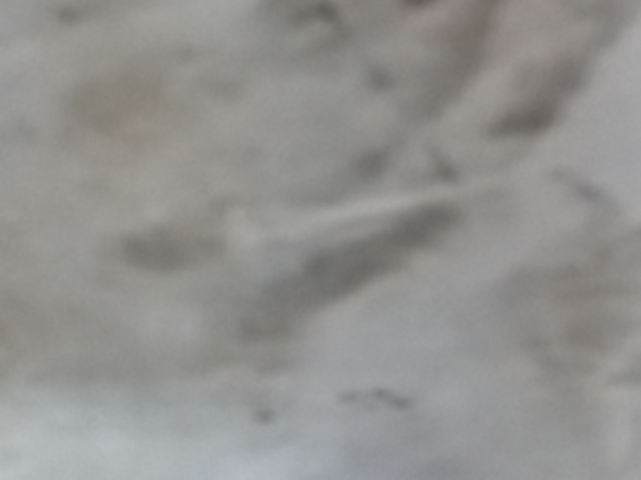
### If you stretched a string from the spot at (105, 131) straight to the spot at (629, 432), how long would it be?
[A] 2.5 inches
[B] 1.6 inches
B

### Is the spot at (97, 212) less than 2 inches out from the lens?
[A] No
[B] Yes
A

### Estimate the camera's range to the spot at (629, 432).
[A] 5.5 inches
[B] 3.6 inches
B

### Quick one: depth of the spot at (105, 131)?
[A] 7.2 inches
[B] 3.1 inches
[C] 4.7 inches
B

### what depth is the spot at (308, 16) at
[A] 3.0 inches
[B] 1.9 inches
A

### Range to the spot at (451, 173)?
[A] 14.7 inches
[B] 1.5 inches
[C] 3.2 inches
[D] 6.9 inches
C

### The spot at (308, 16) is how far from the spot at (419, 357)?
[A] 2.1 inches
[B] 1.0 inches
B

